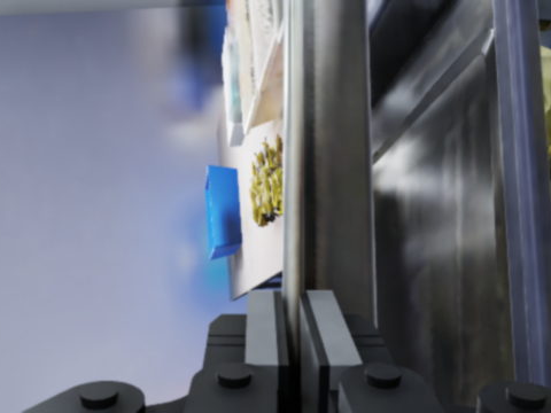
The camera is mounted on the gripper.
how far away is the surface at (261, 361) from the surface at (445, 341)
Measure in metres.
My estimate is 0.169 m.
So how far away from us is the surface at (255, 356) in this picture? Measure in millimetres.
Close to 113 mm.
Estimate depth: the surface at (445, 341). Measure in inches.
Roughly 10.5 in from the viewpoint.
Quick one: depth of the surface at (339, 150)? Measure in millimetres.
Roughly 166 mm.
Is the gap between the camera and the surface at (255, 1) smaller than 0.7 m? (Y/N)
N.
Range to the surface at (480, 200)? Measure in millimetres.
The surface at (480, 200) sits about 238 mm away.
